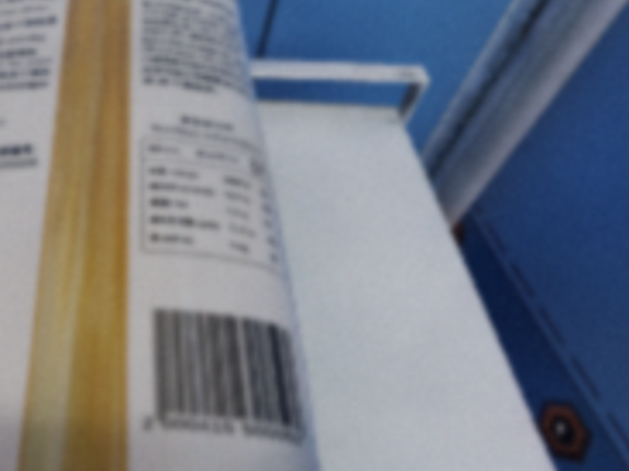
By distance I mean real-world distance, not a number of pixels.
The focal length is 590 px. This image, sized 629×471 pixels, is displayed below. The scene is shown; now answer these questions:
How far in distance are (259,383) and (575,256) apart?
0.463 metres

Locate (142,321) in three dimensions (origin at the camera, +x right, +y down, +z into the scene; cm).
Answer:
(-2.9, 1.4, 9.3)

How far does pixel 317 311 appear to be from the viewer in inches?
9.57

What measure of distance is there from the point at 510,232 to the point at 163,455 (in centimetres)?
52.5

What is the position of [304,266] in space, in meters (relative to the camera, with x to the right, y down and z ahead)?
(-0.009, 0.013, 0.256)

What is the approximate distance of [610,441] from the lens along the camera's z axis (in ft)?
1.654

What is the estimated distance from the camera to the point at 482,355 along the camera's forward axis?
254 millimetres

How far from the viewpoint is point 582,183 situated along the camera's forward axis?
0.516 metres

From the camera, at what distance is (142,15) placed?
0.146 meters

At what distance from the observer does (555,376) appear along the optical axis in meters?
0.543

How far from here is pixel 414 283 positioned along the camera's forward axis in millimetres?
268

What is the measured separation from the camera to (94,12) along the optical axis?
14.4cm

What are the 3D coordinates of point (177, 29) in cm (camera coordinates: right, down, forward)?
(-3.6, -5.1, 14.6)

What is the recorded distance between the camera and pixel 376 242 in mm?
277
